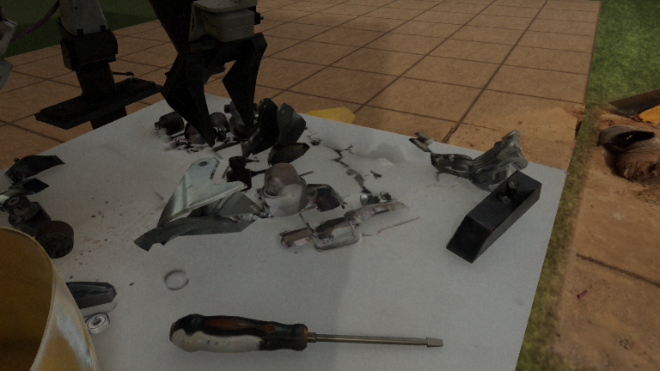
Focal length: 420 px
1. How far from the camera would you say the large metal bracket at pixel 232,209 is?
around 47.2 cm
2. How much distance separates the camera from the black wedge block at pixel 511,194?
around 45.6 cm
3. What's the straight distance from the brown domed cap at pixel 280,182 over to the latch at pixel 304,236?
around 7.3 cm
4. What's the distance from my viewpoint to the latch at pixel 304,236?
around 48.3 cm
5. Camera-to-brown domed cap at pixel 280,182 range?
around 50.6 cm
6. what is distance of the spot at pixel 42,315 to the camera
around 35.5 cm
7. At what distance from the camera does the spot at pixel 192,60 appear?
around 44.0 cm
